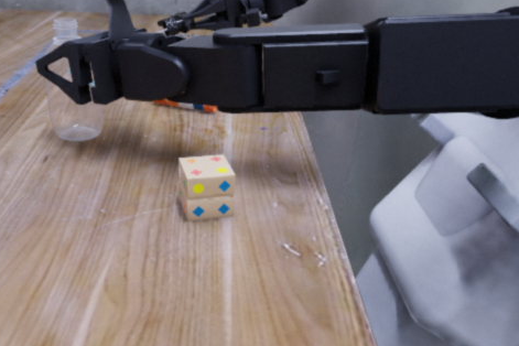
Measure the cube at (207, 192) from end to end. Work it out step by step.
Actual span ≈ 6.4 cm
Opposite edges: (205, 156), (210, 219)
Apparent span = √((210 − 205)² + (219 − 156)²) = 63 px
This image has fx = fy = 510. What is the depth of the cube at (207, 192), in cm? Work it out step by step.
Distance from the camera = focal length × actual span / apparent span = 510 × 6.4 / 63 = 51.8 cm
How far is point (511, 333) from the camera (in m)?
0.771
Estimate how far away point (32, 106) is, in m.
0.753
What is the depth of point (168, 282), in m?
0.424
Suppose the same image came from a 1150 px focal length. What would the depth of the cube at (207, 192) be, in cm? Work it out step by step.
Distance from the camera = focal length × actual span / apparent span = 1150 × 6.4 / 63 = 116.8 cm
